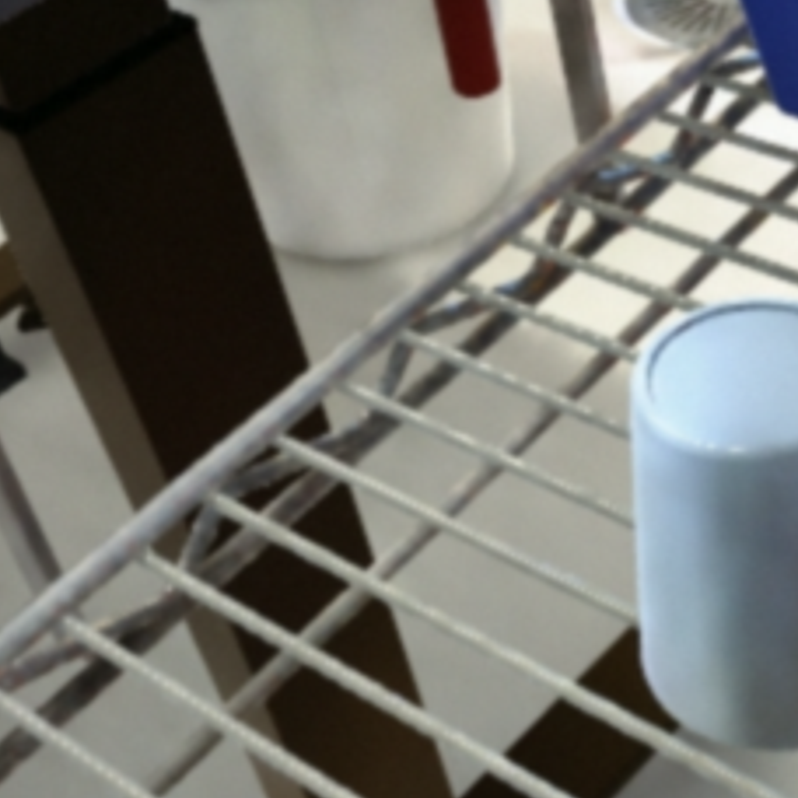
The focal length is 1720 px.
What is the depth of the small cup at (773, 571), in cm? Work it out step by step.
Real size ≈ 7.7 cm
Edges: (758, 298), (783, 752)
Size in pixels = √((783 − 758)² + (752 − 298)²) = 455 px
Distance = focal length × real size / size in pixels = 1720 × 7.7 / 455 = 29.1 cm
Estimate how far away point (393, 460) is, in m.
1.407
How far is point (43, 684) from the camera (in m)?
1.276
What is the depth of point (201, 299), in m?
0.675
